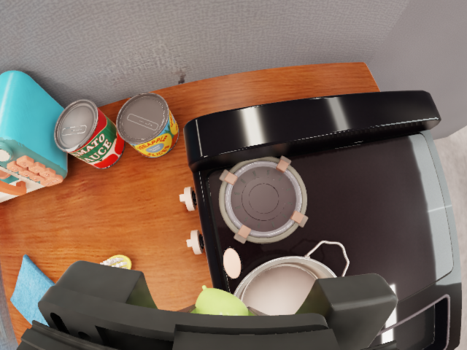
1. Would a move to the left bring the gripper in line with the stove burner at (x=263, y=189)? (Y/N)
N
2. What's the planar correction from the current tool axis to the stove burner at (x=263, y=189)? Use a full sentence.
It's 40 mm to the right and 45 mm up in the gripper's frame.
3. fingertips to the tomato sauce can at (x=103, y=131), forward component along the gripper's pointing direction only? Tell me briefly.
About 149 mm.
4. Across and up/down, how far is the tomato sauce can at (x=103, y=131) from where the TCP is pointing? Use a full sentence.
143 mm to the left and 102 mm up should do it.
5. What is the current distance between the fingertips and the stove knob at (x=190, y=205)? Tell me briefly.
Looks like 129 mm.
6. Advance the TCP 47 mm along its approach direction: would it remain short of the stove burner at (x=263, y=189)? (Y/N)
Y
